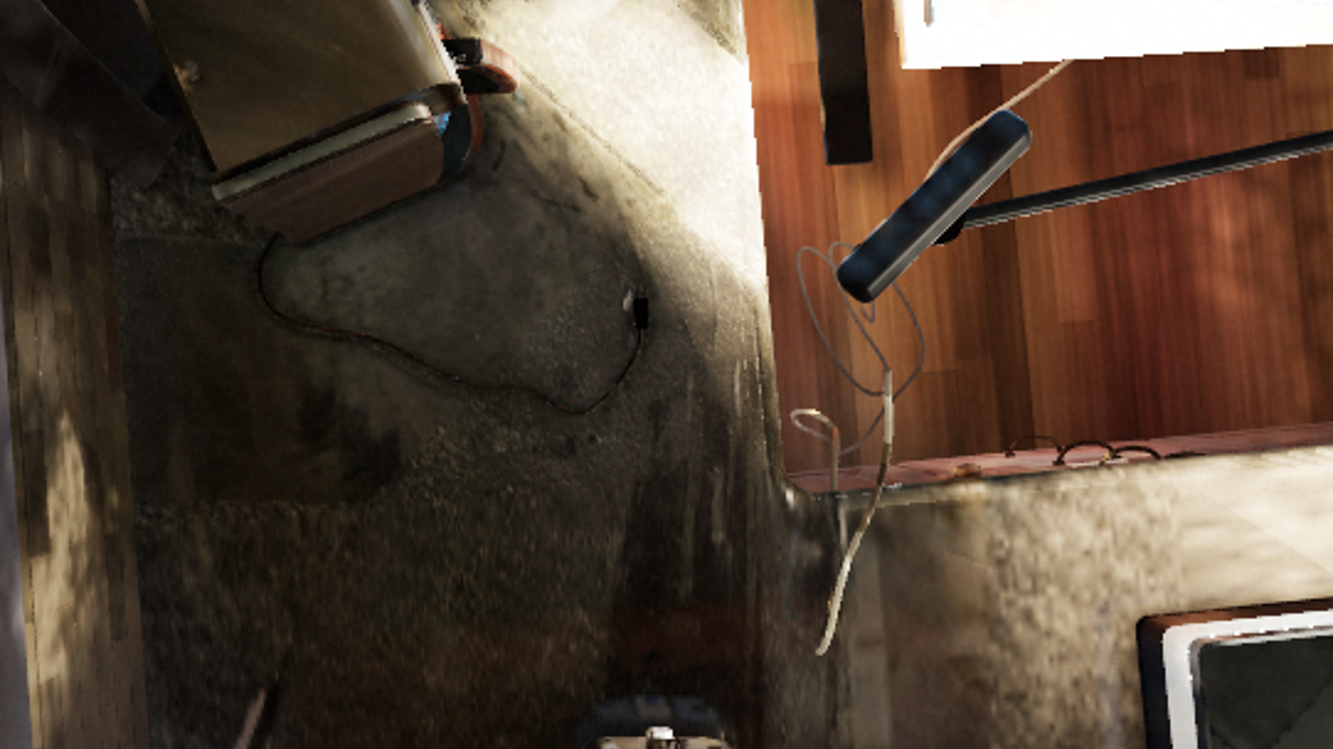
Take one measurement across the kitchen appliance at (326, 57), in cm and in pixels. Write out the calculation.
Actual span ≈ 20.3 cm
Edge pixels: (186, 118), (430, 12)
Span in pixels = √((430 - 186)² + (118 - 12)²) = 266 px
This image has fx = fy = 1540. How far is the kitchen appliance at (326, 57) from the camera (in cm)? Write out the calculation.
Depth = focal length · actual span / span in pixels = 1540 · 20.3 / 266 = 117.5 cm
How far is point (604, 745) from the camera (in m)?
1.454
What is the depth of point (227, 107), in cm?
116.0
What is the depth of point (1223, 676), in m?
1.550
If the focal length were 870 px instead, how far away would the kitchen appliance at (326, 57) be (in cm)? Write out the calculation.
Depth = focal length · actual span / span in pixels = 870 · 20.3 / 266 = 66.4 cm
